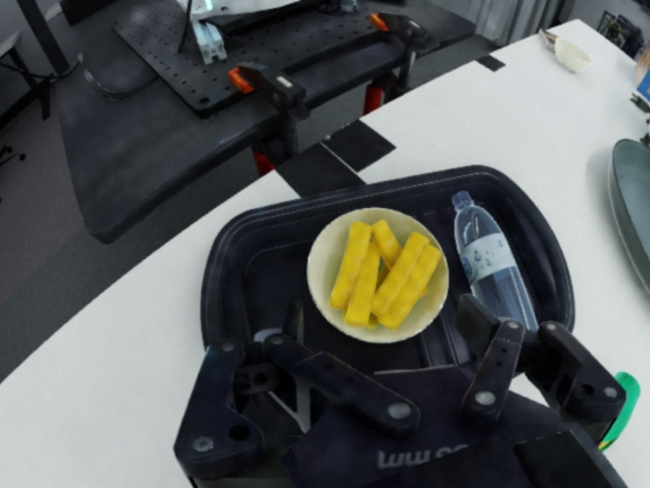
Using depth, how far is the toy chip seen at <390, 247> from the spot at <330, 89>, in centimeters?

roughly 18.9 centimeters

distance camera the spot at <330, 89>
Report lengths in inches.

Close to 11.1 inches.

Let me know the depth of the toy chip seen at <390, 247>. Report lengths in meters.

It's roughly 0.182 meters from the lens.

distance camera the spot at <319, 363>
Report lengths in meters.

0.092 meters from the camera.

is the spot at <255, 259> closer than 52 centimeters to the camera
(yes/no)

Yes

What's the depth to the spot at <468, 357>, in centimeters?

That's 18.2 centimeters.

